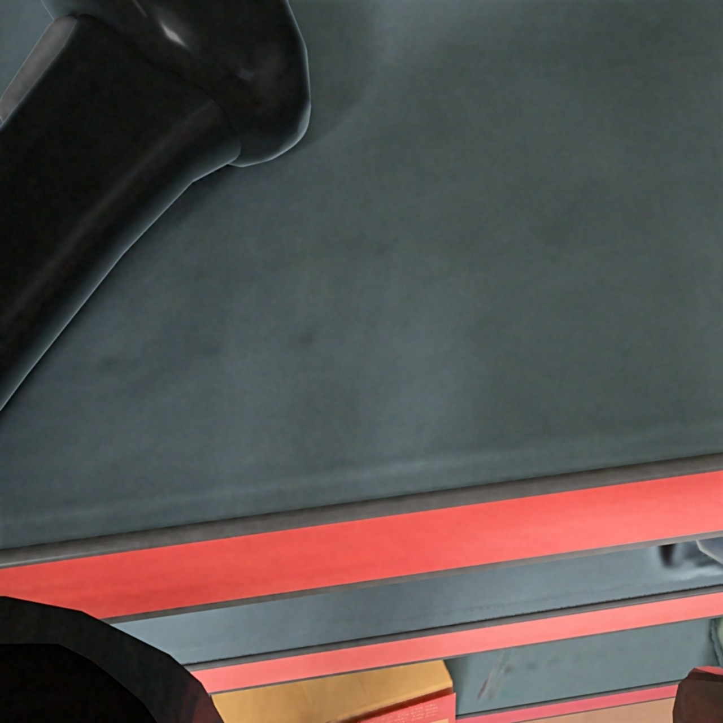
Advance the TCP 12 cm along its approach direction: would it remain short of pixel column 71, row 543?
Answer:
No.
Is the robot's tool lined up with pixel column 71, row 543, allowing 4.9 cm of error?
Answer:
No.
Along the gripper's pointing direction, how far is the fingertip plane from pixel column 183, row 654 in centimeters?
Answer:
25.0 cm.
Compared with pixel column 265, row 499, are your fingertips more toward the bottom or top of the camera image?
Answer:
Bottom.
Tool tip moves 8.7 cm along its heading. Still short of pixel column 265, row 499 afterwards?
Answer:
No.
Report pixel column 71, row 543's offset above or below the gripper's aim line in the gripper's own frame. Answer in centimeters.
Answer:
2.4 cm down.
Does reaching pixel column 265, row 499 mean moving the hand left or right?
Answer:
Left.
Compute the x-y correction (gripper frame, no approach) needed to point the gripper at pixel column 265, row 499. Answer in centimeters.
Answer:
2.8 cm left, 1.9 cm down.
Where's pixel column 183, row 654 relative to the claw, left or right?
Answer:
Left.
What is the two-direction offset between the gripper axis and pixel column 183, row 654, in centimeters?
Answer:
10.6 cm left, 26.1 cm down.
